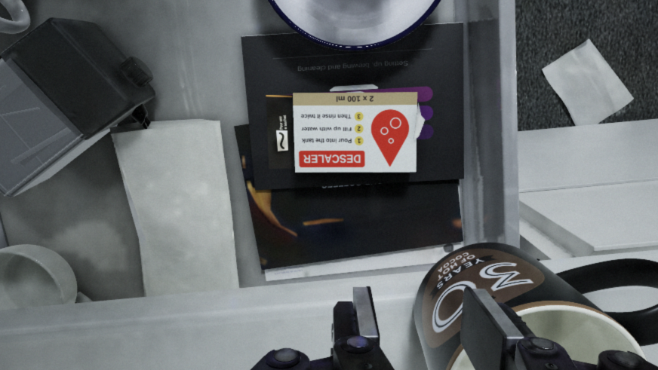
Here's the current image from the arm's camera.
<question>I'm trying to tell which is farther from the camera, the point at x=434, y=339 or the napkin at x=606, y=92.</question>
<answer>The napkin at x=606, y=92.</answer>
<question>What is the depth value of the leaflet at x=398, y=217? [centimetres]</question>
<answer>47.3 centimetres.</answer>
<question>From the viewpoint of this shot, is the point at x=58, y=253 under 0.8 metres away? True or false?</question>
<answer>True.</answer>
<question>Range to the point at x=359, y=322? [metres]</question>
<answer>0.133 metres.</answer>
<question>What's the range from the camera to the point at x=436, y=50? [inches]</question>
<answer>17.2 inches.</answer>
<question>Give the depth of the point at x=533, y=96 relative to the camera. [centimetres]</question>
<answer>113.4 centimetres.</answer>
